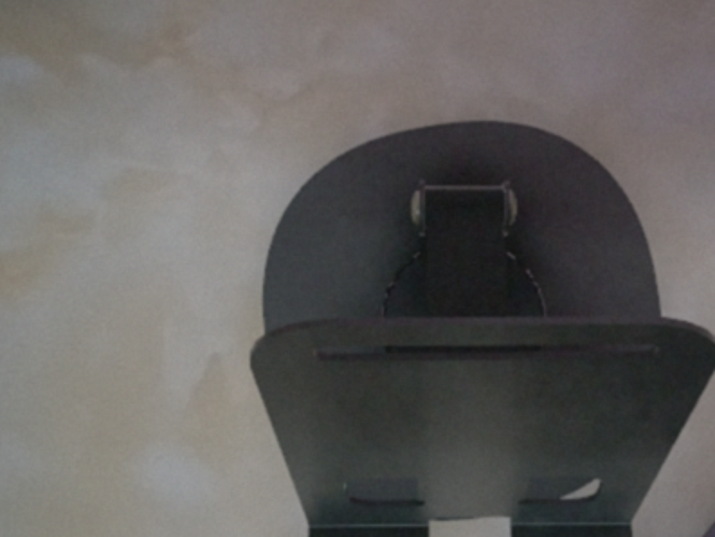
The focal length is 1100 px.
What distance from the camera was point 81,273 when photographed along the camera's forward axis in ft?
0.785

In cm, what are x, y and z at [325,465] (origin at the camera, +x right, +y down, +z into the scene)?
(-0.5, 3.0, 16.9)

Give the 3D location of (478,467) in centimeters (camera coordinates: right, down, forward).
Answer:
(1.9, 3.1, 16.8)

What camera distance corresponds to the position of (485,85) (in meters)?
0.234

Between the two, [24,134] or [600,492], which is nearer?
[600,492]

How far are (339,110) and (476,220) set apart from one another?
42mm

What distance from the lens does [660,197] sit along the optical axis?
0.758 ft

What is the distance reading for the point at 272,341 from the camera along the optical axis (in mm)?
130

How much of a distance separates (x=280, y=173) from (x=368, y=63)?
30mm

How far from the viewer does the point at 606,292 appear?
0.230 meters

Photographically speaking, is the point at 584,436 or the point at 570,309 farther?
the point at 570,309

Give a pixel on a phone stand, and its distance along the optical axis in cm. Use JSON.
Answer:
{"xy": [492, 377], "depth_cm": 13.8}

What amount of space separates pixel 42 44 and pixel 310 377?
0.133 metres

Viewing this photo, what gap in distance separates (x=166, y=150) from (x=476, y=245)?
72 mm

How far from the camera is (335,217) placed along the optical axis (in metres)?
0.234

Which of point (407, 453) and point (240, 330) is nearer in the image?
point (407, 453)

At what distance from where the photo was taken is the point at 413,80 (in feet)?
0.772

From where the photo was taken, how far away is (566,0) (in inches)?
9.19
